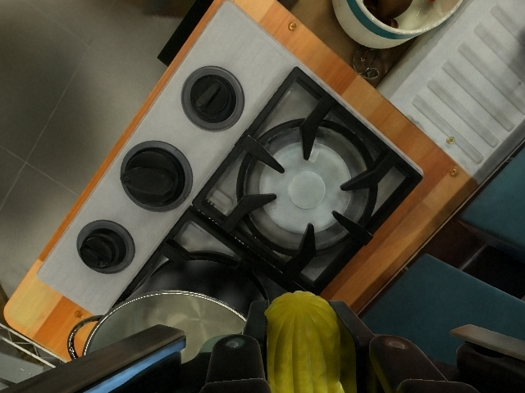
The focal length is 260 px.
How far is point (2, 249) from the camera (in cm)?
84.6
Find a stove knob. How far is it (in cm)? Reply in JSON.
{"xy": [105, 246], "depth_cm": 21.7}
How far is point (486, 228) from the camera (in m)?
0.166
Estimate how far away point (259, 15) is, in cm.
21.4
